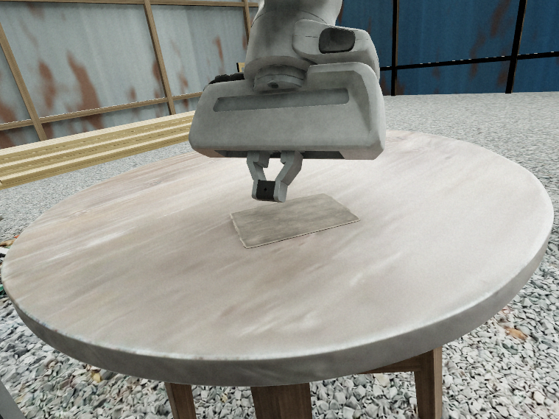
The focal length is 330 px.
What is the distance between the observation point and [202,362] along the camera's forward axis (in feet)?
0.597

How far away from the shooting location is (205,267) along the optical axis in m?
0.259

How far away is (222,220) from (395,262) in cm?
17.5

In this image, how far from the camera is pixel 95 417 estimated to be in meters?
0.745

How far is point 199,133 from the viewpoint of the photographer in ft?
1.121

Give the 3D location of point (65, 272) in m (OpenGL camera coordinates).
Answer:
(-0.181, -0.053, -0.276)

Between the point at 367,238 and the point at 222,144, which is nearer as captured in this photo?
the point at 367,238

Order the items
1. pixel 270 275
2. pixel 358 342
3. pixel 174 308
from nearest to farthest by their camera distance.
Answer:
pixel 358 342, pixel 174 308, pixel 270 275

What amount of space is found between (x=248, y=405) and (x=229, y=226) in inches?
22.87

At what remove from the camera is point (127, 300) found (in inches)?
9.10

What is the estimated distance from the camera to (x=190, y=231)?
32.0 centimetres

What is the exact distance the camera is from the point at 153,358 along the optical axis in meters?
0.188

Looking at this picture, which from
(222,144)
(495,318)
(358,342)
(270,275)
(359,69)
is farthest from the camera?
(495,318)

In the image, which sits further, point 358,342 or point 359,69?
point 359,69

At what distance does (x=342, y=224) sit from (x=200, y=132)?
0.174 metres

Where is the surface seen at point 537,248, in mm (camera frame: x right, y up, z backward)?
(192, -29, -243)

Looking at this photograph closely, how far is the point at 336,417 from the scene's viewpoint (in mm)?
675

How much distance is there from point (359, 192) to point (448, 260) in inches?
5.62

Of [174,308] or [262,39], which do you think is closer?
[174,308]

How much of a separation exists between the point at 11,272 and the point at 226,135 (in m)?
0.228

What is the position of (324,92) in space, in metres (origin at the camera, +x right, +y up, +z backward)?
(0.040, 0.105, -0.291)

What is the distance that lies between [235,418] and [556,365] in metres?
0.712

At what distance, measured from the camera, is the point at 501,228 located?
0.885 feet
